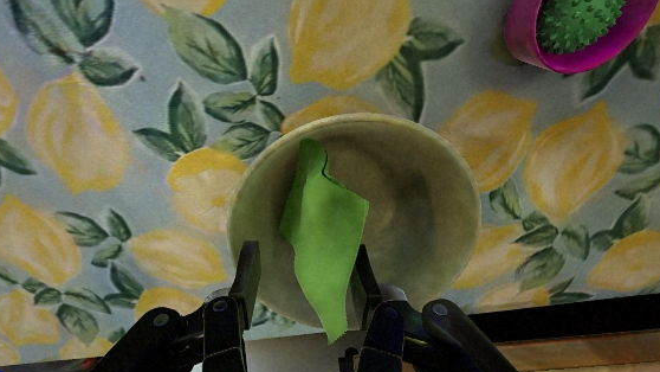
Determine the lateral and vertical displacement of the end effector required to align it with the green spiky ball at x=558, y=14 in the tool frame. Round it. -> 13 cm right, then 12 cm up
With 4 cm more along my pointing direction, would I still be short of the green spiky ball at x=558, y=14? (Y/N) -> Y
